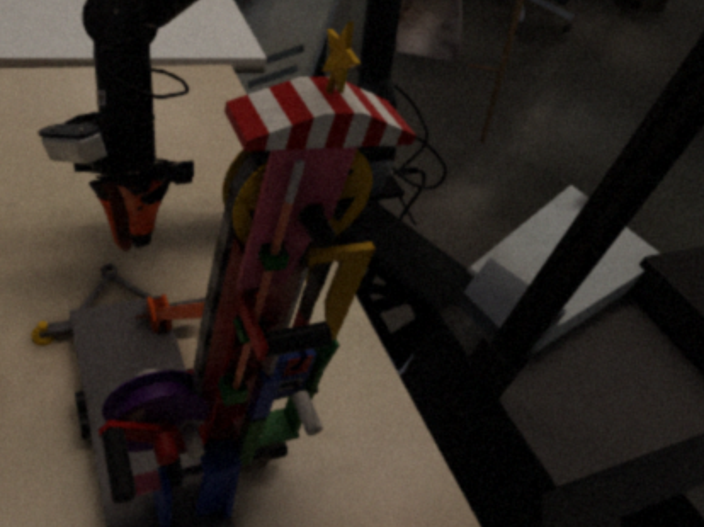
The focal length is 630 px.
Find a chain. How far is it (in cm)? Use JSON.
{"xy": [204, 330], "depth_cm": 40.2}
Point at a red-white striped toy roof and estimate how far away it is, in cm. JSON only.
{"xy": [312, 111], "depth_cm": 28.8}
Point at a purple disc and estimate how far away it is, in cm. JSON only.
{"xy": [162, 395], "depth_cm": 42.6}
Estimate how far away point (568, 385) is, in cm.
83.7
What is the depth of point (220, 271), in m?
0.36
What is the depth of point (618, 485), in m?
0.73
